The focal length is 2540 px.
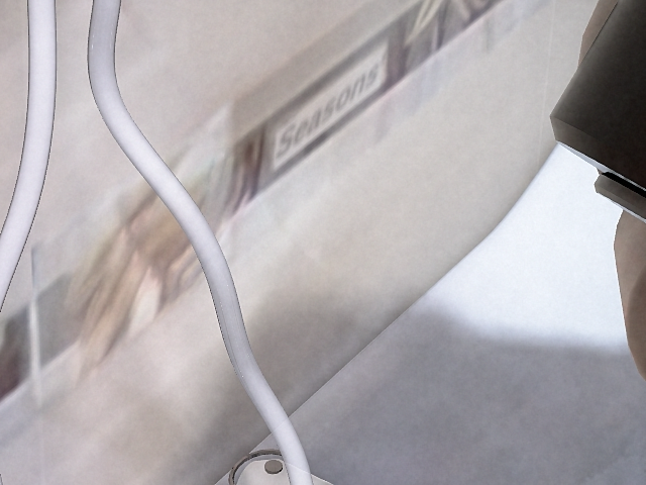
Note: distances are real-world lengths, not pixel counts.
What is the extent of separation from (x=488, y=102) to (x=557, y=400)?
112 mm

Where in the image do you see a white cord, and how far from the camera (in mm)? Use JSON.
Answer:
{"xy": [149, 160], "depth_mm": 630}

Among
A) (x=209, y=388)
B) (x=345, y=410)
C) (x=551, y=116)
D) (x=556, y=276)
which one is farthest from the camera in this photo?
(x=556, y=276)

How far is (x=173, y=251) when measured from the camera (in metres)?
0.781

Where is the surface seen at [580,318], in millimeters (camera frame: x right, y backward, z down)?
(97, -958, 29)

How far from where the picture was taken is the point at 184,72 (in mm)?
747

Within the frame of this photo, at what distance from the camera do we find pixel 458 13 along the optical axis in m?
0.888

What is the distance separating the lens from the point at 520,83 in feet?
3.134

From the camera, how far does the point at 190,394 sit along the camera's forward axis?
2.708 feet

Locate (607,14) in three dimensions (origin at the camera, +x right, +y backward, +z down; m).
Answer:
(0.054, -0.487, -0.044)

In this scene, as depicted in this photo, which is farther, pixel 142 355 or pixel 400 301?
pixel 400 301

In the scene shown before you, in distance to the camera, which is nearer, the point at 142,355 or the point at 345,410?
the point at 142,355

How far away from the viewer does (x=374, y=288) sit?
0.914 m

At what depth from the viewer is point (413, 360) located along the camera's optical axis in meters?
0.917

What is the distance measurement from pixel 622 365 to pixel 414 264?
8.9 cm

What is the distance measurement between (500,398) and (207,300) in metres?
0.153

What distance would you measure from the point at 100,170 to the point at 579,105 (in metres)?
0.332

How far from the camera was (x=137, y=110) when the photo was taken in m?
0.733
